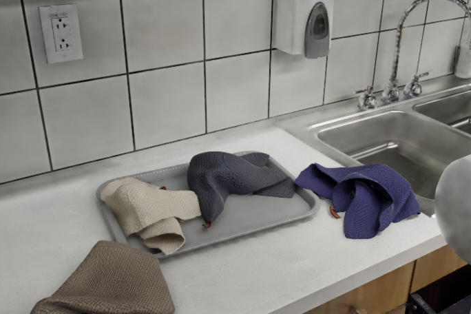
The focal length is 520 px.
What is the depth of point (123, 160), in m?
1.257
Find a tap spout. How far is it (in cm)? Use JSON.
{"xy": [408, 9], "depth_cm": 148.8}
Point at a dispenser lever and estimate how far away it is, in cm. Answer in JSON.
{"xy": [317, 16], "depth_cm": 130.3}
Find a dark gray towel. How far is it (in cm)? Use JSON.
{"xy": [208, 168], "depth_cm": 110.7}
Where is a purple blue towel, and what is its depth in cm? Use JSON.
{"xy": [363, 222], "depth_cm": 102.5}
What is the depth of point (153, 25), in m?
1.195
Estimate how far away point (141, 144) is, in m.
1.299
